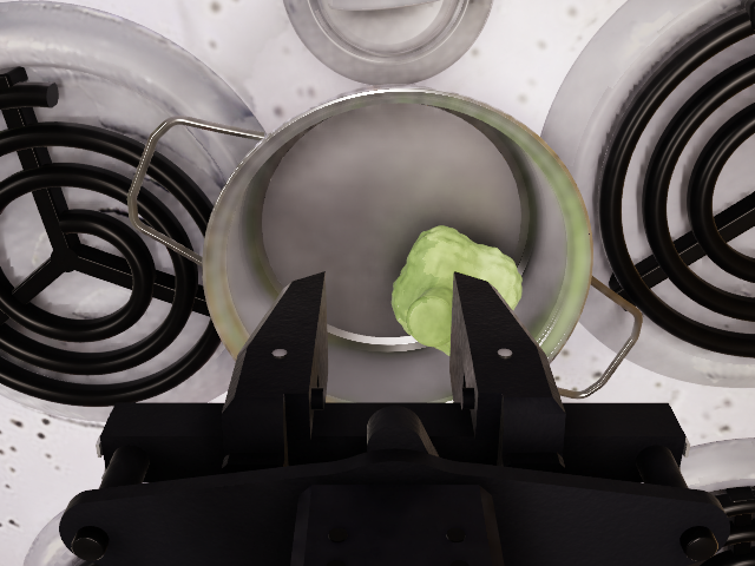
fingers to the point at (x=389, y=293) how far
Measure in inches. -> 3
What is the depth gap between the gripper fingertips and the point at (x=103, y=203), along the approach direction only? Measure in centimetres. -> 7
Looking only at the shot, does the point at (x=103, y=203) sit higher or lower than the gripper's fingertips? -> higher
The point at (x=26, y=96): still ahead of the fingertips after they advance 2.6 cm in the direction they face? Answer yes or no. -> yes
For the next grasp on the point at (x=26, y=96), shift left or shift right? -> left
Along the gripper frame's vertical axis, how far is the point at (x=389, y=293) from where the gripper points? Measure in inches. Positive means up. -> -1
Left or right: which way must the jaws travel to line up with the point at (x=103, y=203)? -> left
